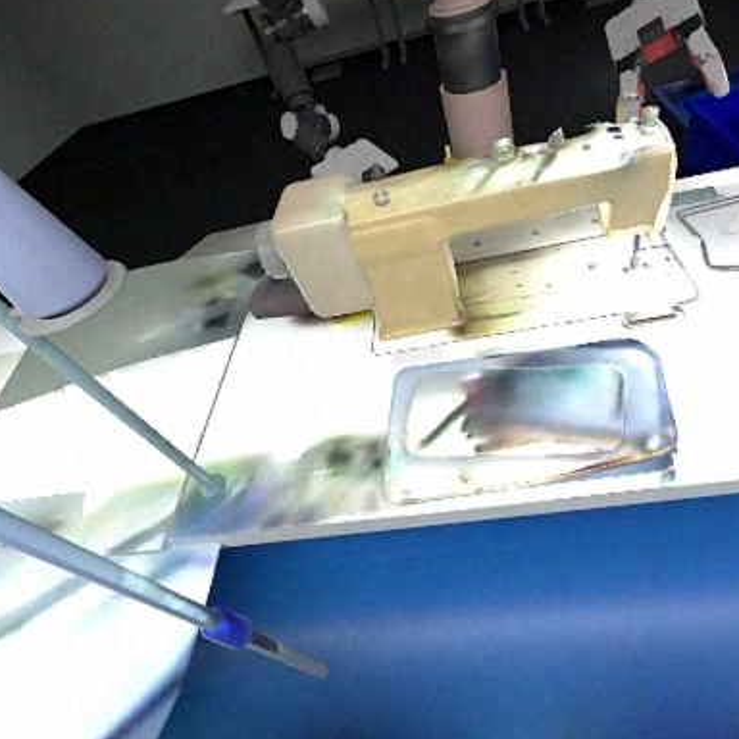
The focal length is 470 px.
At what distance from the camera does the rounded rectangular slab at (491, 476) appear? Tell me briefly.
The camera sees the rounded rectangular slab at (491, 476) at a depth of 53.4 cm.
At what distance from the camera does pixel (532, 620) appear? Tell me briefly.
The camera sees pixel (532, 620) at a depth of 65.4 cm.
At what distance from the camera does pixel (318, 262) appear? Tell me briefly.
The camera sees pixel (318, 262) at a depth of 62.0 cm.
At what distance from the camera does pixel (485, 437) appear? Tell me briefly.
The camera sees pixel (485, 437) at a depth of 54.4 cm.
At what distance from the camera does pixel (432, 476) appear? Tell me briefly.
The camera sees pixel (432, 476) at a depth of 56.1 cm.
